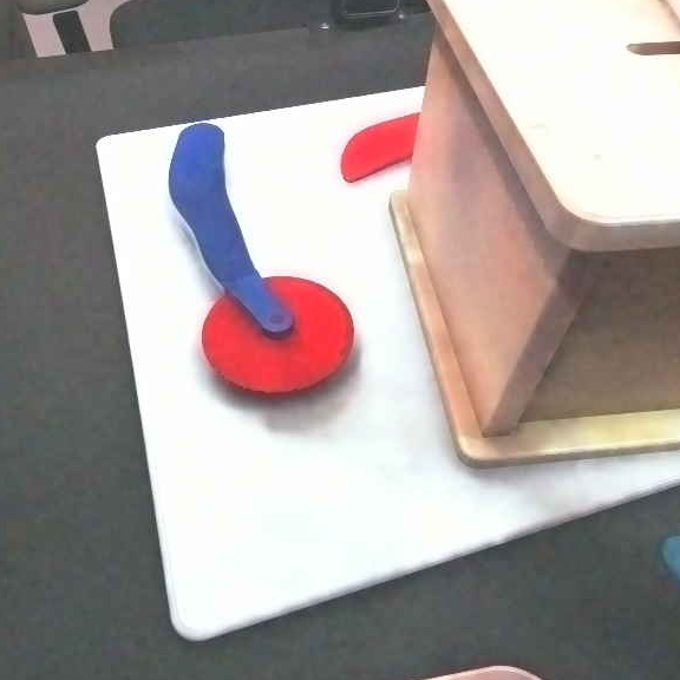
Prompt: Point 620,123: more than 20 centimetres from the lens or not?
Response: No

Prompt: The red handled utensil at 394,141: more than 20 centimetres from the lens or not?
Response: Yes

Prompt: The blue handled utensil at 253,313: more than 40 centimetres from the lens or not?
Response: No

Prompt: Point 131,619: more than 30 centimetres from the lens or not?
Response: No

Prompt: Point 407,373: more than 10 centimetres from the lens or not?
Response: Yes

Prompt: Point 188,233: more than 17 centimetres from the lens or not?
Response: Yes

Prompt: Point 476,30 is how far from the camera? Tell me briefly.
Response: Roughly 18.5 centimetres.

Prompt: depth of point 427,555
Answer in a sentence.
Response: Its depth is about 19.2 centimetres.

